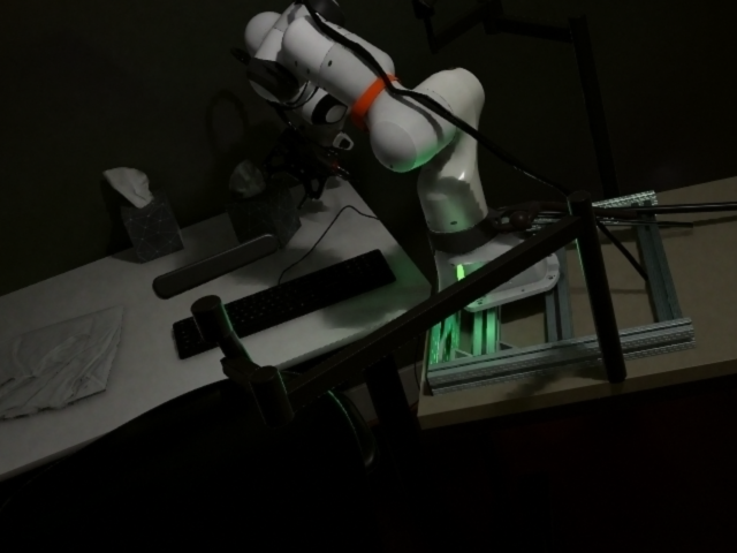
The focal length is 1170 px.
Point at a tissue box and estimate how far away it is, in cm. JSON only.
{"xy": [154, 242], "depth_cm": 272.6}
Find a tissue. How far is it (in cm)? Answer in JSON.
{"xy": [243, 183], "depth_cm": 257.5}
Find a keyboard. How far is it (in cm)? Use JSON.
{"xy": [366, 272], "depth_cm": 237.8}
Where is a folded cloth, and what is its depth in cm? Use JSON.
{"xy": [67, 364], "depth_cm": 234.5}
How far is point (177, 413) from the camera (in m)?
1.548
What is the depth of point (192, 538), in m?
1.615
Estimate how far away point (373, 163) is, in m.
2.957
